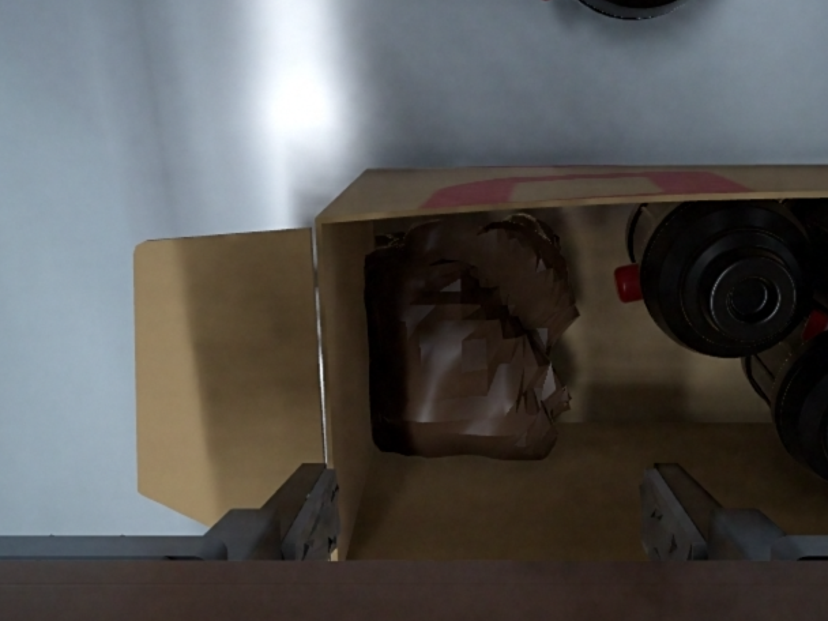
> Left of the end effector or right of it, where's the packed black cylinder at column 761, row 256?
Right.
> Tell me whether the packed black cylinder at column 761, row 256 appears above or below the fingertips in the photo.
Above.
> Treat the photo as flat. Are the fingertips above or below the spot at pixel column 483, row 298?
Below.
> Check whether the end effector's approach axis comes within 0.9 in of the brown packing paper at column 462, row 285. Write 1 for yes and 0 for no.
0
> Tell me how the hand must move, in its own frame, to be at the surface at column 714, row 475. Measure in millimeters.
60 mm to the right / 16 mm down / 72 mm forward.
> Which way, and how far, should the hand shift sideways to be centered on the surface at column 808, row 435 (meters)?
0.076 m to the right.
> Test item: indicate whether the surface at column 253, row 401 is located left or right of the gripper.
Left.
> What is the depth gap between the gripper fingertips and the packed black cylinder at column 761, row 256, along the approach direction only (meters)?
Around 0.029 m.
